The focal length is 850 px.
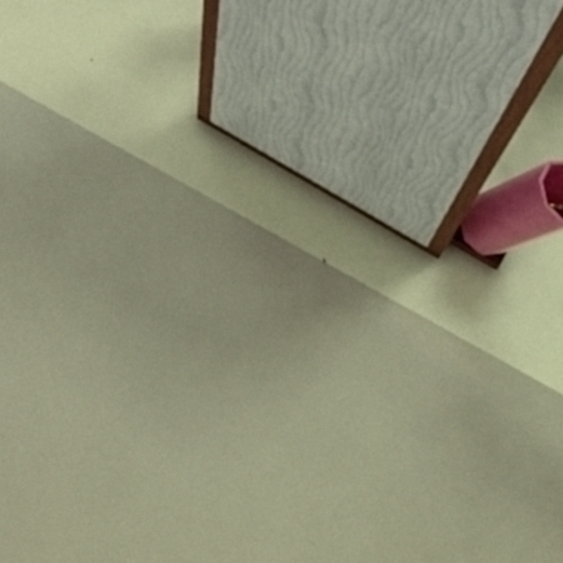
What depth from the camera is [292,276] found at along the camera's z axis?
619mm

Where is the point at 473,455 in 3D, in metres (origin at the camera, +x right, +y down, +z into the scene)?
(0.132, 0.119, 0.575)

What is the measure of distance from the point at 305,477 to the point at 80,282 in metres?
0.20

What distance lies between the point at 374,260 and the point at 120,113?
224 millimetres

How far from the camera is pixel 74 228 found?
24.24 inches

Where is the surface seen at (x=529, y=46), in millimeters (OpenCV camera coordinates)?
(132, -125, 434)

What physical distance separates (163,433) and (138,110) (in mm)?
254

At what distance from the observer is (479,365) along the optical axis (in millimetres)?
605

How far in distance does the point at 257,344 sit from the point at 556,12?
0.983ft

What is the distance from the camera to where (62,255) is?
0.61 metres

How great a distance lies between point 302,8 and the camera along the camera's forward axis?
1.661ft

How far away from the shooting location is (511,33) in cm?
43.3

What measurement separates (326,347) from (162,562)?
17.3cm

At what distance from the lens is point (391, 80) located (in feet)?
1.68

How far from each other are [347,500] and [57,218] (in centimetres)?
28.0

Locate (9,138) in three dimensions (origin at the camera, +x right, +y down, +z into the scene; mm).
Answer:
(-196, -105, 641)

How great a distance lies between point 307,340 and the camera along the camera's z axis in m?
0.60

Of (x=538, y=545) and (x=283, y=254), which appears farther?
(x=283, y=254)

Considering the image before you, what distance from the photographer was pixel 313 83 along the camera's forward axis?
55.6 centimetres
